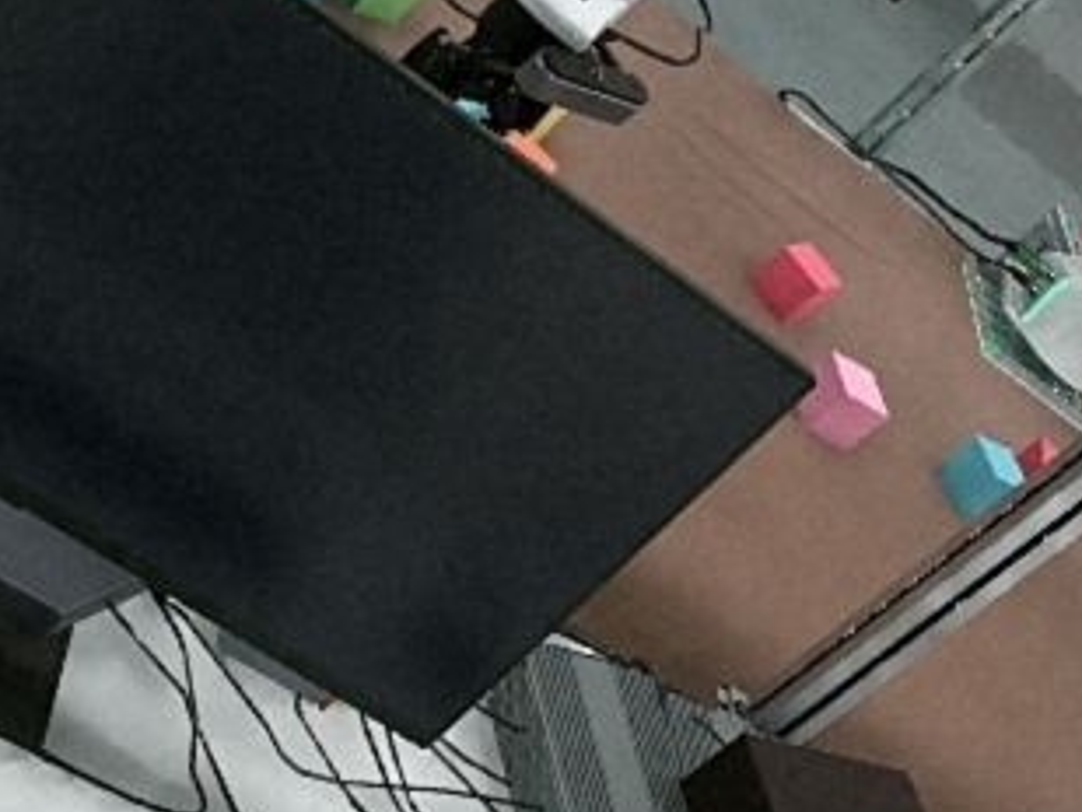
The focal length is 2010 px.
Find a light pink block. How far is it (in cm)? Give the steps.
Location: (828, 411)
Endpoints: (823, 438), (863, 368)
Span in the image = √((863 - 823)² + (438 - 368)²) = 81 px
Real span ≈ 8.3 cm
Distance = focal length × real span / span in the image = 2010 × 8.3 / 81 = 206.0 cm
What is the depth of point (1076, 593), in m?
2.158
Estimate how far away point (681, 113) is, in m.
2.290
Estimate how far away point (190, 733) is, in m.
1.164
